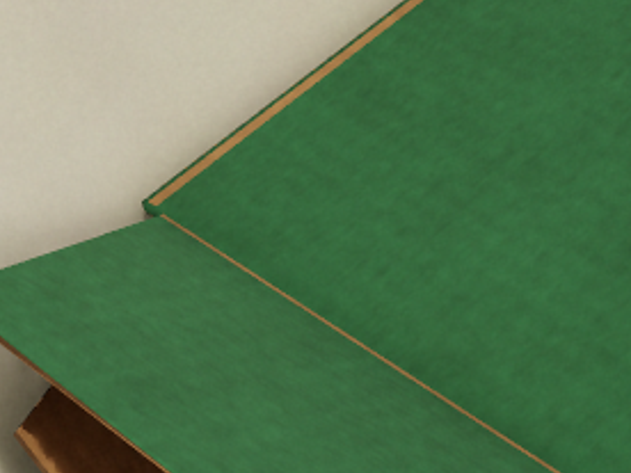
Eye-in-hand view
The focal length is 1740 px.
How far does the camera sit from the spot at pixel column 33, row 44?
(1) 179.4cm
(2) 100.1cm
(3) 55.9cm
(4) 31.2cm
4
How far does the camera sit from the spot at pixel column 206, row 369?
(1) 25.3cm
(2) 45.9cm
1
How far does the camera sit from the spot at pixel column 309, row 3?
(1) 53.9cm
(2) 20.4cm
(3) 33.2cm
3
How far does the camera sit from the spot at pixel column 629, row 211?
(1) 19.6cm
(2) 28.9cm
2
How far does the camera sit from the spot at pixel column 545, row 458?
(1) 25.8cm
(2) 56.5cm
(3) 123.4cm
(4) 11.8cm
1
